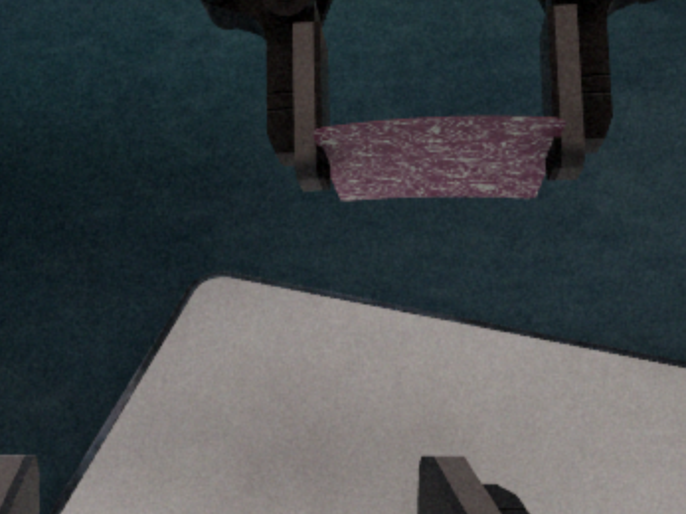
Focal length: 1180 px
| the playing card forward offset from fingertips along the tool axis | 86mm |
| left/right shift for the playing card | right: 65mm |
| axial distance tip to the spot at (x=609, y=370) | 202mm |
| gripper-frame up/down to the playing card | up: 55mm |
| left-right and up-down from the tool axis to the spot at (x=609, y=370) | right: 134mm and down: 32mm |
